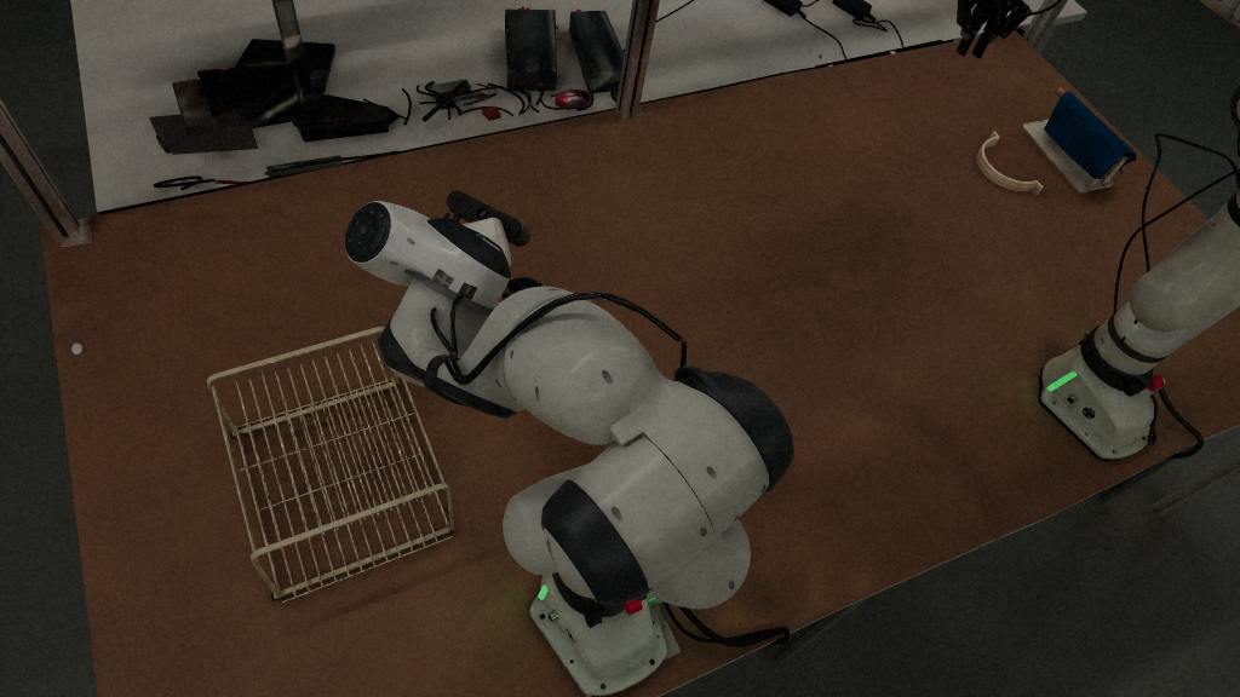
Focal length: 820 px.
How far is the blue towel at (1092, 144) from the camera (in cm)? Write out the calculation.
Real span ≈ 21.9 cm
Edge pixels: (1053, 109), (1122, 172)
Span in pixels = √((1122 - 1053)² + (172 - 109)²) = 93 px
Distance = focal length · real span / span in pixels = 820 · 21.9 / 93 = 193.1 cm
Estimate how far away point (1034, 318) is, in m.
1.690
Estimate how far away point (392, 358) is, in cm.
88.6
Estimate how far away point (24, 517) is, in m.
1.911
